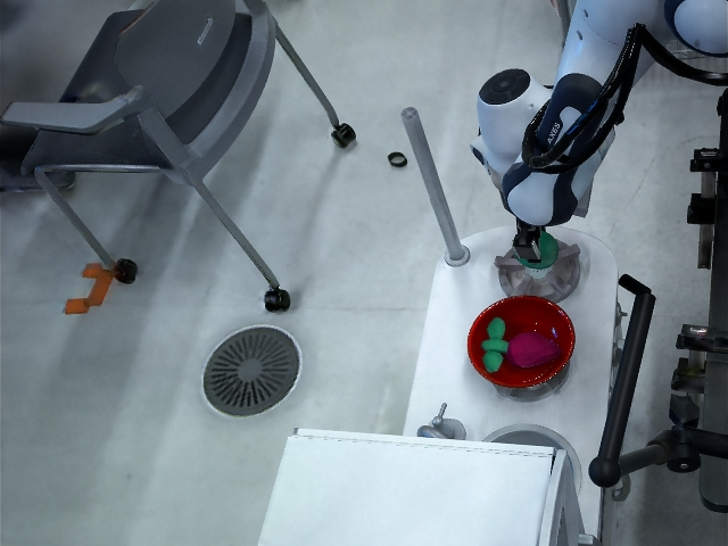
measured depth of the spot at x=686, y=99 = 2.32 metres
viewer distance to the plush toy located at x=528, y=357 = 1.46 metres
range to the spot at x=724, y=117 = 1.30 metres
